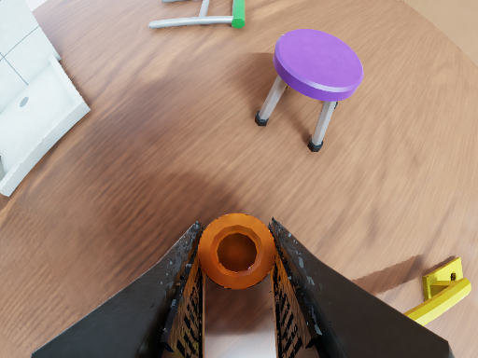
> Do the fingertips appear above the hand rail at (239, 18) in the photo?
No.
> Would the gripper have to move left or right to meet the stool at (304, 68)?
The answer is right.
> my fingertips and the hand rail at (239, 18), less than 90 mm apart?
no
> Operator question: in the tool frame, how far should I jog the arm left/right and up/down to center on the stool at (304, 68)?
The gripper should go 1.2 in right and 2.4 in up.
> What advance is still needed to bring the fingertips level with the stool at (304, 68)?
1.4 in more.
